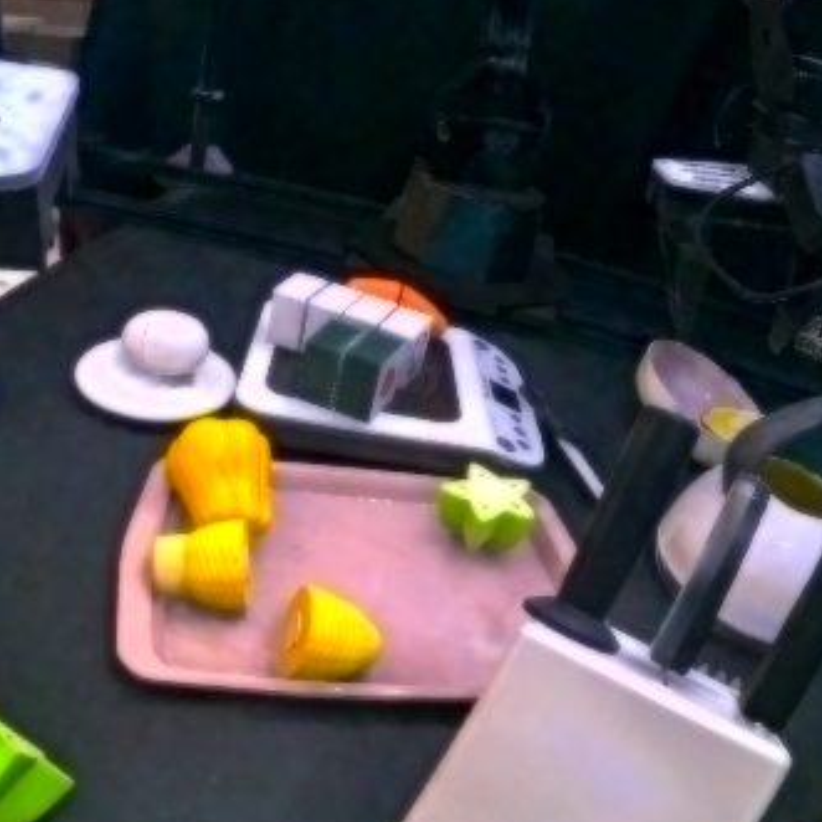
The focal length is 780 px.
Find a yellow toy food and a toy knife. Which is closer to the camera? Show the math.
Yellow toy food: at (311, 632), depth ≈ 28.3 cm
Toy knife: at (691, 622), depth ≈ 17.8 cm
Depths: 17.8 < 28.3
Answer: toy knife
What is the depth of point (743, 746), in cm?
14.1
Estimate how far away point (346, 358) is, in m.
0.401
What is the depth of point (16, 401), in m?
0.433
